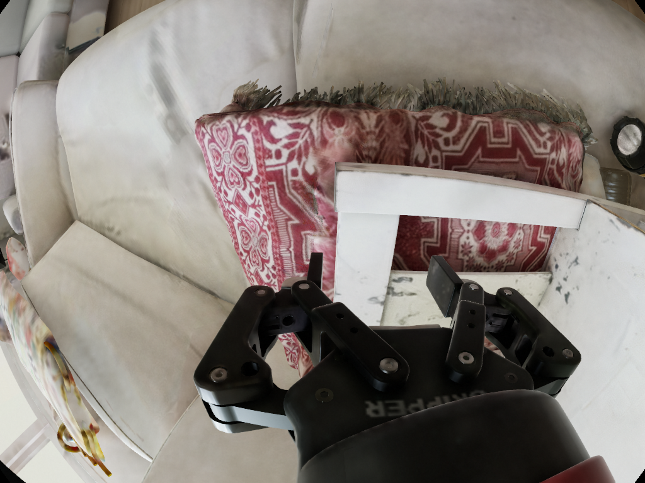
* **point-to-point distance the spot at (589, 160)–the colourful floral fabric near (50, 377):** 87 cm
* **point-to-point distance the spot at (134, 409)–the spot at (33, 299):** 58 cm
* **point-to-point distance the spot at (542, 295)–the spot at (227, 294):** 57 cm
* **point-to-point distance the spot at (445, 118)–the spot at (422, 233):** 11 cm
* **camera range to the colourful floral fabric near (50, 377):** 25 cm
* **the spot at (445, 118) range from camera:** 20 cm
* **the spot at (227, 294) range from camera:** 57 cm
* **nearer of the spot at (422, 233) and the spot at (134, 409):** The spot at (422, 233)
